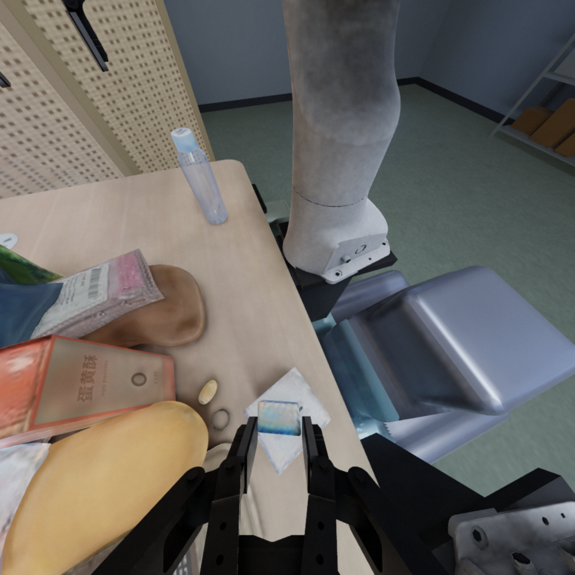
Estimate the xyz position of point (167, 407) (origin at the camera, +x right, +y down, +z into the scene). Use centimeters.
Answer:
(-14.1, 14.1, 20.3)

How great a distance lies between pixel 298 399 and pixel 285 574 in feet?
0.385

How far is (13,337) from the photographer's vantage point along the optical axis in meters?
0.195

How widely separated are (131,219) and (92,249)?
10.5cm

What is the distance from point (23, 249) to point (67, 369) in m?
0.502

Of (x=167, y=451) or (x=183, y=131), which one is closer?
(x=167, y=451)

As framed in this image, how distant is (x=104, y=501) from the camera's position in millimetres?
149

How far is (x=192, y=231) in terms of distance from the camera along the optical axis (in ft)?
1.347

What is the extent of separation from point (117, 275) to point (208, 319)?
0.139m

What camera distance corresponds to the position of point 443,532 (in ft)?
0.624

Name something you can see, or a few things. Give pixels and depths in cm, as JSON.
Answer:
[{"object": "clear water bottle", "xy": [217, 214], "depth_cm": 39.2}, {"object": "snack bag", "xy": [85, 297], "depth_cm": 22.2}]

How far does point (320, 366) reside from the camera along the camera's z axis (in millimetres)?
275

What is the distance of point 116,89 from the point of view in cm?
61.9

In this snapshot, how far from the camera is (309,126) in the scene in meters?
0.166

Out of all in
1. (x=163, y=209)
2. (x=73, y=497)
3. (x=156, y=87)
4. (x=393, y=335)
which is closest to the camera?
(x=73, y=497)

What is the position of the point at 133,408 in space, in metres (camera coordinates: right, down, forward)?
(-0.163, 0.128, 0.183)

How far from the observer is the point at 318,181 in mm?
200

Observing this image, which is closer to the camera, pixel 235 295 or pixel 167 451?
pixel 167 451
